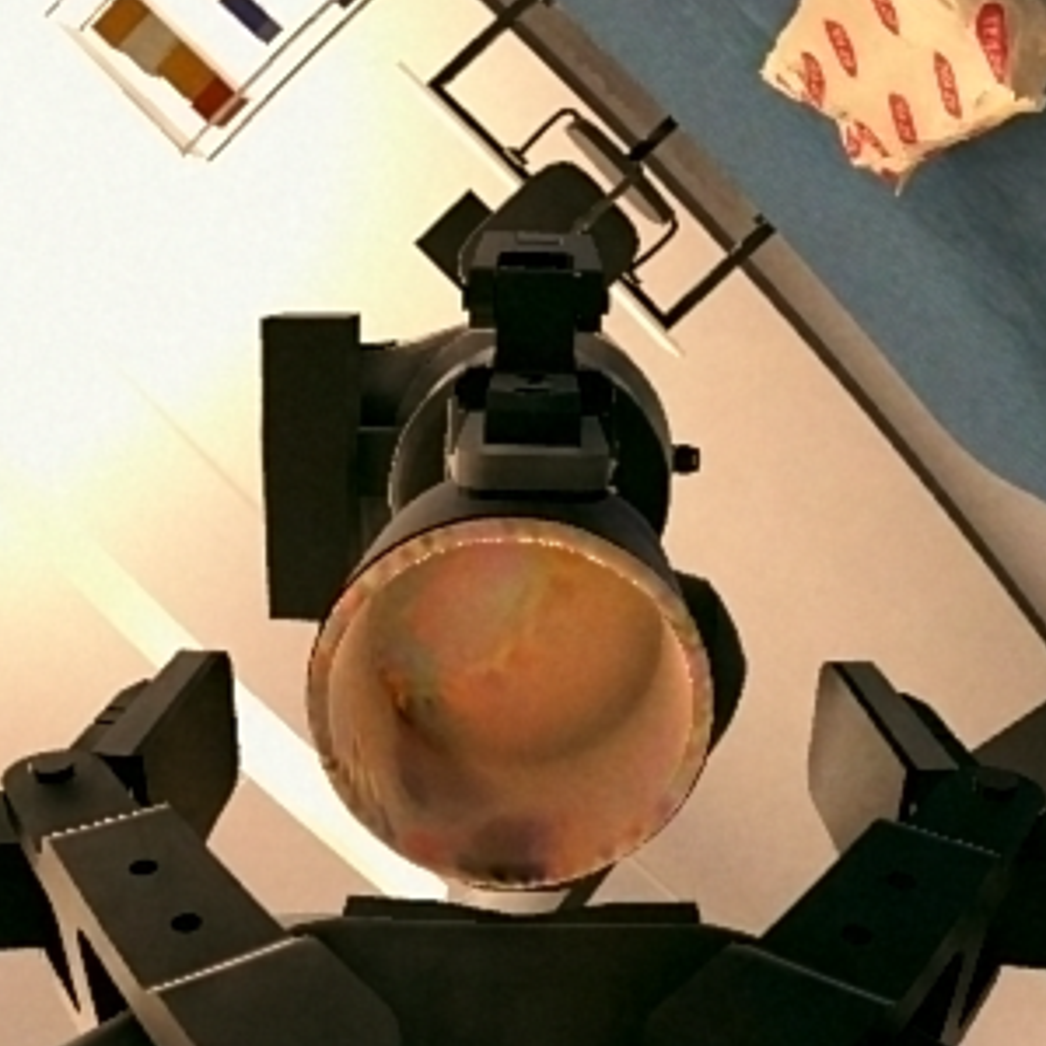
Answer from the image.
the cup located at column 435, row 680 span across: 5.7 cm
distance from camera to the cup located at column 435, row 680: 17.9 cm
